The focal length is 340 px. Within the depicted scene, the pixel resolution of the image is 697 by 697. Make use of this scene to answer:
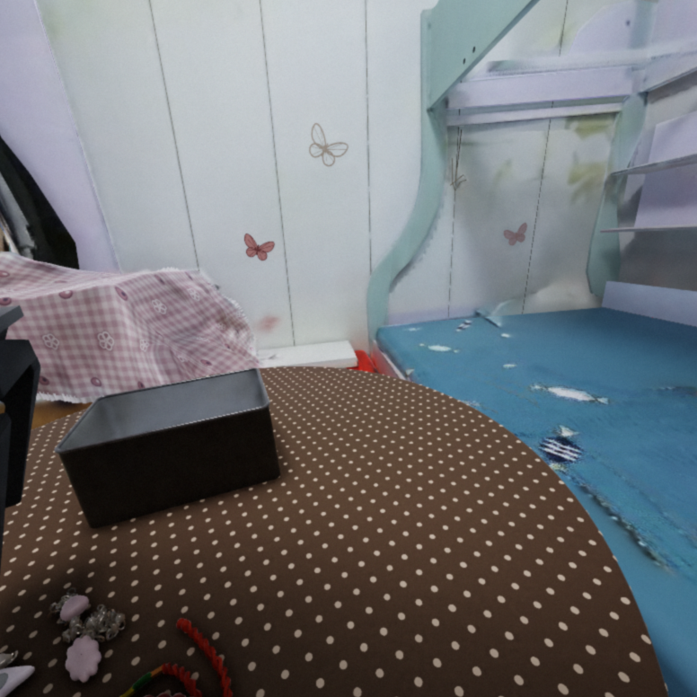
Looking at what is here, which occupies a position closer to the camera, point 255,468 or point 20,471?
point 20,471

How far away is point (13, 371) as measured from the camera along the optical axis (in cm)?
14.1

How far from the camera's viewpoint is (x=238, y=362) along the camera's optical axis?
47.83 inches

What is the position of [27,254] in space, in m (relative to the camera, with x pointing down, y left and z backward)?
(-0.345, 1.245, -1.174)

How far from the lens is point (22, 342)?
0.164 metres

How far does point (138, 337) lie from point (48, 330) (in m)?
0.224

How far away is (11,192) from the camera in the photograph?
1129 millimetres

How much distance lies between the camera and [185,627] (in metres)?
0.163

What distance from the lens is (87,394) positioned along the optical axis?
893 mm

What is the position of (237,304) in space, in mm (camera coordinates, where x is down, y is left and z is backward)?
(-191, 569, -1498)

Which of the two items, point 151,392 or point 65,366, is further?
point 65,366

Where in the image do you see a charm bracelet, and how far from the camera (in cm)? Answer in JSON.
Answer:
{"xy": [83, 659], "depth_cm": 14.7}

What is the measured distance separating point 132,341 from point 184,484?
803mm

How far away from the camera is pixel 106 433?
0.960 ft

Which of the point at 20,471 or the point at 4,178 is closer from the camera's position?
the point at 20,471

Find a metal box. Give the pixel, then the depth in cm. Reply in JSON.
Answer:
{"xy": [129, 436], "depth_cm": 22.3}

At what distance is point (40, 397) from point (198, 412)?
0.922 m

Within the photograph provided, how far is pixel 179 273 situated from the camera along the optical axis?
1.250m

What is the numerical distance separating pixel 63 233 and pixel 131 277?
0.624 metres
